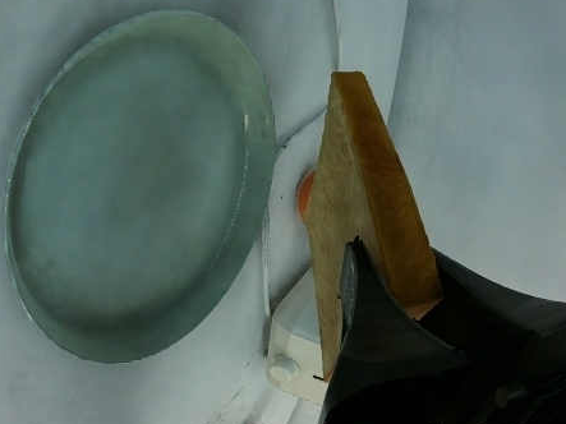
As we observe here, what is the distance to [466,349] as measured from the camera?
7.6 centimetres

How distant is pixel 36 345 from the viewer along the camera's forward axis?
132mm

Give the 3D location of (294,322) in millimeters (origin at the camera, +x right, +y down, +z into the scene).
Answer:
(13, 111, 345)

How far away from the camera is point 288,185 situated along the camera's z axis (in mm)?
337

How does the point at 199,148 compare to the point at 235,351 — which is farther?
the point at 235,351

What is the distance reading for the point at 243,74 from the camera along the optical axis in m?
0.198

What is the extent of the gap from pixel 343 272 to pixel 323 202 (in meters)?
0.071

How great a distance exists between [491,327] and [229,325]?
27.3cm

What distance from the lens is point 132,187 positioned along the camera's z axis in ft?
0.520

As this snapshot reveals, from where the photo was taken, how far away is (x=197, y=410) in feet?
1.016

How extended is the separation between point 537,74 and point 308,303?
702mm

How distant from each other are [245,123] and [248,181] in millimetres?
43

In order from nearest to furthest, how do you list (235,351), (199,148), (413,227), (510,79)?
(413,227) → (199,148) → (235,351) → (510,79)

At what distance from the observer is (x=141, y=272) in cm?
18.1

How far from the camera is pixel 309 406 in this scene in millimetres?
778

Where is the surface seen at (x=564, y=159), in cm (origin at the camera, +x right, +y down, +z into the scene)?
(59.9, -9.1, 58.2)

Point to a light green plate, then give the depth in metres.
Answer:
(105, 156), 0.139 metres

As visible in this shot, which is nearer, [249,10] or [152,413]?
[249,10]
